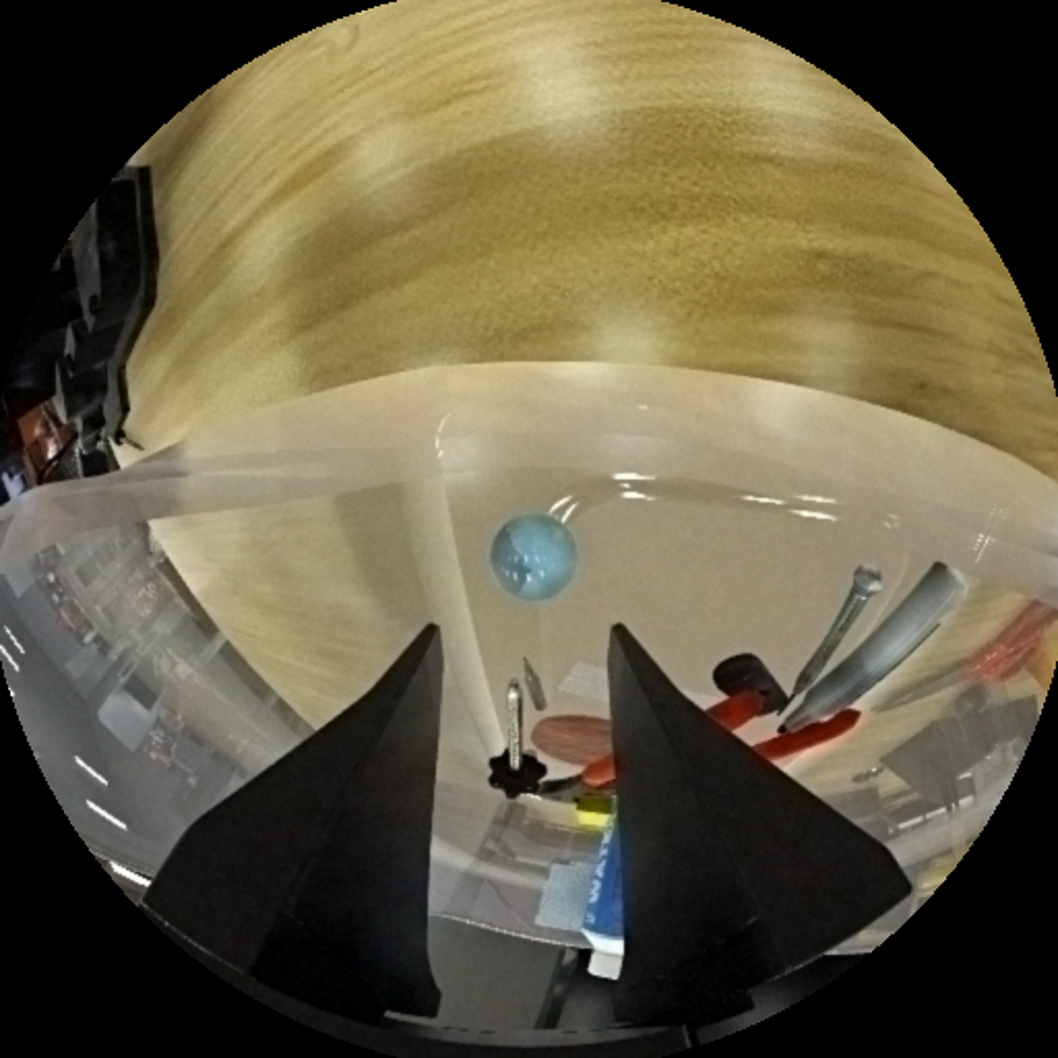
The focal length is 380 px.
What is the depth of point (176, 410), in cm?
12.9
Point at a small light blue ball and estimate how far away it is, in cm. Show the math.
Pixel: (536, 575)
Edges: (534, 512), (534, 602)
Apparent size = 602 - 512 = 90 px
Actual size: about 2.3 cm
Distance from the camera = focal length * actual size / apparent size = 380 * 2.3 / 90 = 9.7 cm
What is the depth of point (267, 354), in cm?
10.0
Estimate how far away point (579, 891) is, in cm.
20.3
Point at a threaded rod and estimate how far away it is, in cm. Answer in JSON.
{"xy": [513, 773], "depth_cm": 18.9}
